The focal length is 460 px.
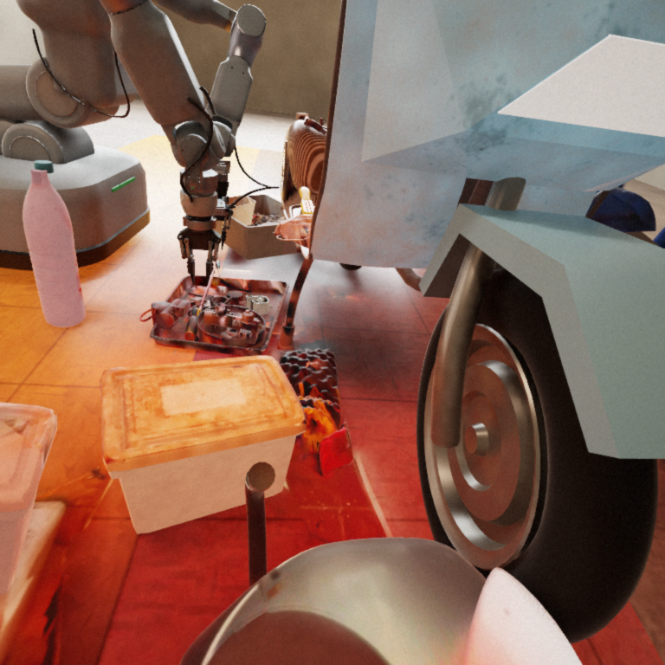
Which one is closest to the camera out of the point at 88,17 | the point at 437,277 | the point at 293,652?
the point at 293,652

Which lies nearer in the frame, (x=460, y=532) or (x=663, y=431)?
(x=663, y=431)

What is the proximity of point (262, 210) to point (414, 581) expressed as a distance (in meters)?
1.585

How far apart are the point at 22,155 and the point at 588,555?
141.9cm

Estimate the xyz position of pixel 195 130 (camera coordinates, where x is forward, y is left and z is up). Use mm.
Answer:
(873, 261, 384)

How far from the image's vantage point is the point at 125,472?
0.508 metres

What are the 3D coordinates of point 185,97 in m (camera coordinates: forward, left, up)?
(0.812, 0.259, 0.415)

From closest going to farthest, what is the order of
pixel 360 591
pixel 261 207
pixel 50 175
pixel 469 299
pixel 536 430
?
1. pixel 360 591
2. pixel 536 430
3. pixel 469 299
4. pixel 50 175
5. pixel 261 207

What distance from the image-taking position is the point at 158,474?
1.785 ft

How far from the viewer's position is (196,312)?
1067mm

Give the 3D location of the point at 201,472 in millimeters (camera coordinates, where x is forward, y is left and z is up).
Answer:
(575, 164, -175)

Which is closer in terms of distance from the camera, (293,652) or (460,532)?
(293,652)

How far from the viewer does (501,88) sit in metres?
0.390

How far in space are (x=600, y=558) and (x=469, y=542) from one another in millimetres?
205

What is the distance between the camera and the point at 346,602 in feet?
1.241

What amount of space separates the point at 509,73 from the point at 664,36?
111 mm

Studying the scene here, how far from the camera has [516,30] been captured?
1.238ft

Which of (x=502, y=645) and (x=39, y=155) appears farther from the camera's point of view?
(x=39, y=155)

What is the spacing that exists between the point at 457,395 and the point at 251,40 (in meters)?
1.235

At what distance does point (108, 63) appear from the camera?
3.540 ft

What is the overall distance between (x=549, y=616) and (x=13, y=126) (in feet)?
4.735

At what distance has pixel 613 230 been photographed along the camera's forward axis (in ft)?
1.528

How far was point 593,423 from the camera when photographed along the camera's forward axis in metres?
0.288
